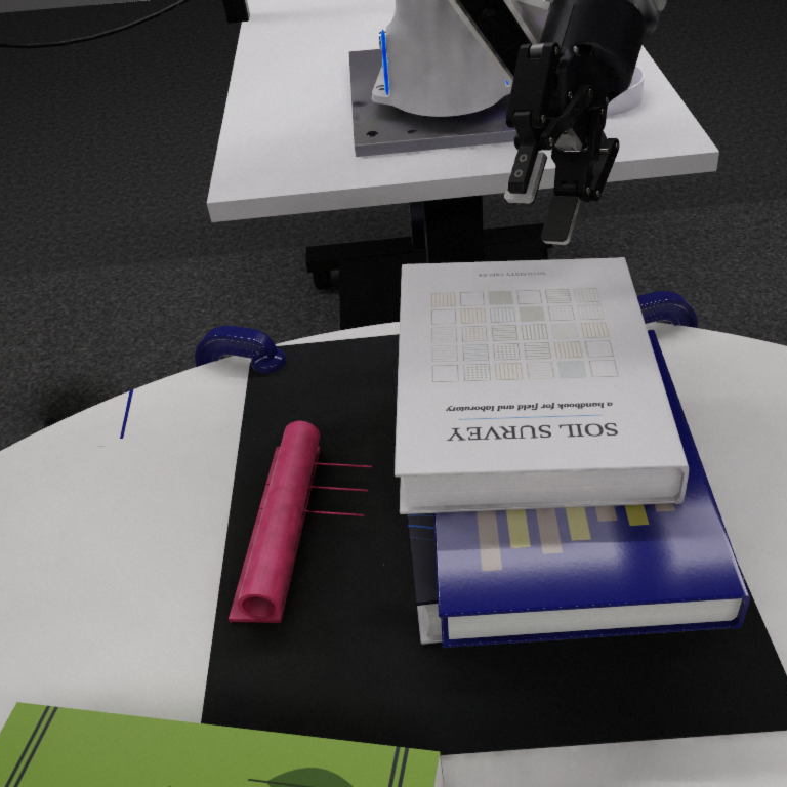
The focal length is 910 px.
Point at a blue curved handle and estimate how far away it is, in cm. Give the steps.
Location: (257, 339)
Endpoints: (197, 344), (284, 352)
Size in pixels = √((284 - 197)² + (352 - 344)²) = 87 px
True size ≈ 8.1 cm
Distance = focal length × true size / size in pixels = 910 × 8.1 / 87 = 84.7 cm
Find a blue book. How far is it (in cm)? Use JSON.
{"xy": [596, 554], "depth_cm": 55.2}
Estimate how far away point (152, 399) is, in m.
0.810
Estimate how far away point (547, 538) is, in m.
0.563
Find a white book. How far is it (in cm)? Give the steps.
Location: (546, 421)
Endpoints: (397, 389), (661, 379)
Size in pixels = √((661 - 397)² + (389 - 379)²) = 264 px
True size ≈ 18.0 cm
Distance = focal length × true size / size in pixels = 910 × 18.0 / 264 = 62.0 cm
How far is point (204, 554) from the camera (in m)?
0.674
